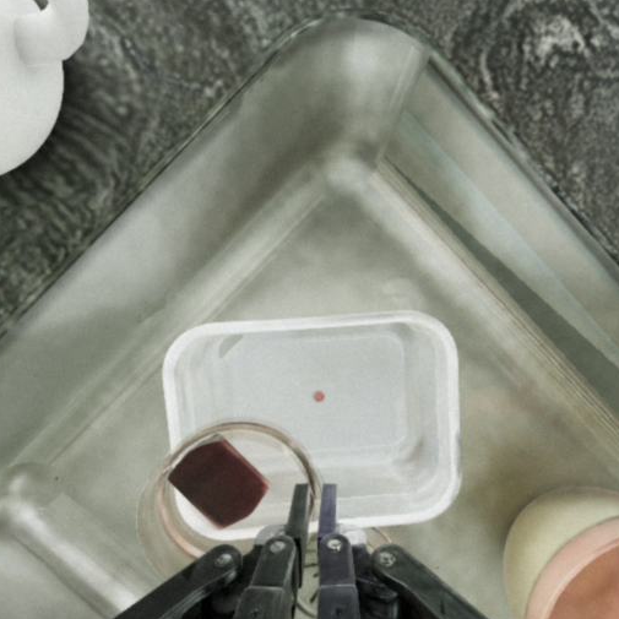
What is the distance between the camera and the beige bowl at pixel x=528, y=537?
Options: 24 cm | 12 cm | 3 cm | 6 cm

24 cm

What is the distance between the camera and the spot at x=248, y=264?
Options: 19 cm | 13 cm | 27 cm

27 cm

What is the distance between the camera and the spot at x=253, y=142?
Options: 42 cm | 66 cm | 26 cm | 17 cm

17 cm

What is the distance between the camera and the spot at x=210, y=305?
Options: 28 cm | 15 cm

28 cm

What is the distance between the camera and the spot at x=142, y=213?
Options: 9 cm | 4 cm | 6 cm | 15 cm

15 cm

What is the distance between the camera and the spot at x=428, y=191?
Options: 51 cm | 33 cm | 21 cm

21 cm

